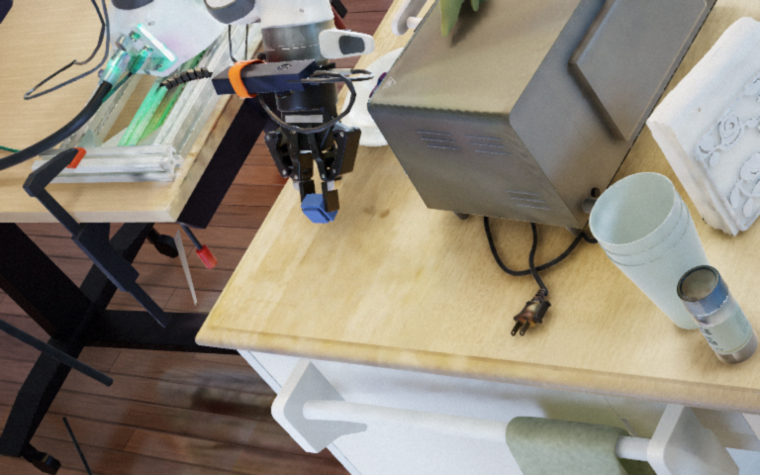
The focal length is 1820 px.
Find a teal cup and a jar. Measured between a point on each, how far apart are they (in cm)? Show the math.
Teal cup: pixel (613, 216), depth ~ 178.3 cm
Jar: pixel (719, 310), depth ~ 171.0 cm
Difference in the image plane ~ 12.8 cm
Depth difference = 178.3 - 171.0 = 7.3 cm
Total distance = sqrt(difference in the image plane**2 + depth difference**2) = sqrt(12.8**2 + 7.3**2) = 14.7 cm
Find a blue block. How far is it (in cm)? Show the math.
Location: (314, 213)
Edges: (305, 196), (330, 221)
Span in pixels = sqrt((330 - 305)**2 + (221 - 196)**2) = 35 px
Real span ~ 4.3 cm
Depth = focal length * real span / span in pixels = 1820 * 4.3 / 35 = 223.6 cm
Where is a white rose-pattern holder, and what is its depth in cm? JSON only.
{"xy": [755, 161], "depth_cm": 184.6}
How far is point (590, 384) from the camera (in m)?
1.85
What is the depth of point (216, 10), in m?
2.19
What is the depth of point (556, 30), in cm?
190.1
